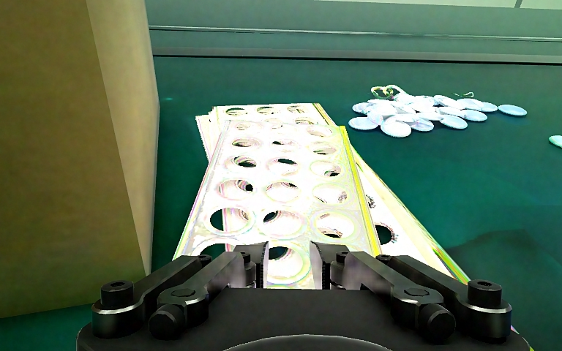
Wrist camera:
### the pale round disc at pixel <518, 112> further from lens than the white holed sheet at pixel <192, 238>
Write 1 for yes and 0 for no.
1

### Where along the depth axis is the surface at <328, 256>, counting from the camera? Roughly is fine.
14cm

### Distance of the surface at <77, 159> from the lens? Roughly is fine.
15cm

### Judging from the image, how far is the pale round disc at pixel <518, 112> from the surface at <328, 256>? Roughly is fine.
42cm

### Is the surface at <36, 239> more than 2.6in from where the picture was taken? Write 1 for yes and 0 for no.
1

